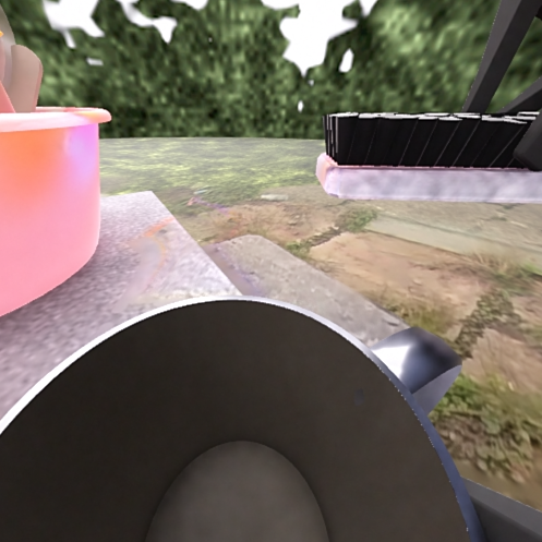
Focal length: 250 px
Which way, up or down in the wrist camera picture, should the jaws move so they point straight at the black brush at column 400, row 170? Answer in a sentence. It's up.
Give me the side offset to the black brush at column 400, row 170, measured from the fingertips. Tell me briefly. Just about 0.070m to the right.
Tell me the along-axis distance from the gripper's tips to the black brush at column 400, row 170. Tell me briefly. Estimated 0.045m.
